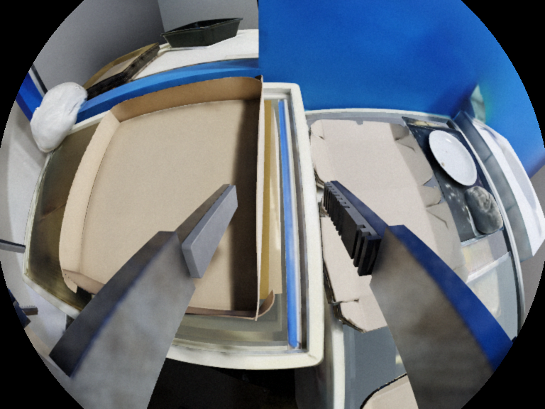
does the camera sit more than 1 metre from the white plastic bag at pixel (72, 118) -> nope
Tell me the distance from the camera to the spot at (319, 16). Measure in meters. -> 0.294
Give the depth of the black tub at pixel (217, 26) relative to the camera. Measure in meters. -> 0.574
What depth does the camera see the white plate at pixel (453, 160) at in meters? -> 0.400
